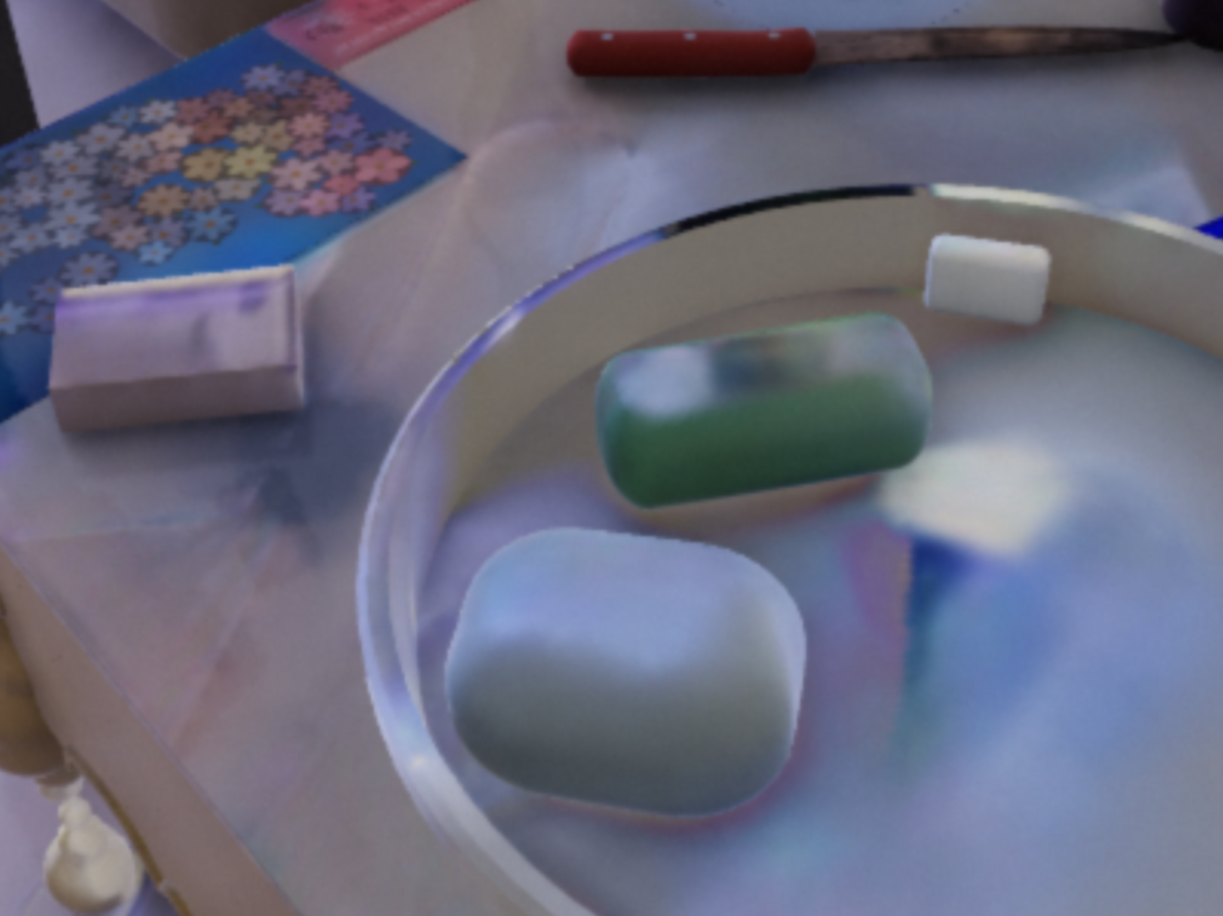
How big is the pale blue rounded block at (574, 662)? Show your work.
Real size: about 8.8 cm
Edge pixels: (450, 644), (799, 697)
Apparent size = sqrt((799 - 450)^2 + (697 - 644)^2) = 353 px
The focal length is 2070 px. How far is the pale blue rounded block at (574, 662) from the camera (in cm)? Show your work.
Depth = focal length * real size / apparent size = 2070 * 8.8 / 353 = 51.6 cm
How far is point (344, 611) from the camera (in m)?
0.685
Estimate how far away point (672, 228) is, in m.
0.659
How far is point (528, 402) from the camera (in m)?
0.652
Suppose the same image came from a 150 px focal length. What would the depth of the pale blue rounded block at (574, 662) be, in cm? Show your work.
Depth = focal length * real size / apparent size = 150 * 8.8 / 353 = 3.7 cm
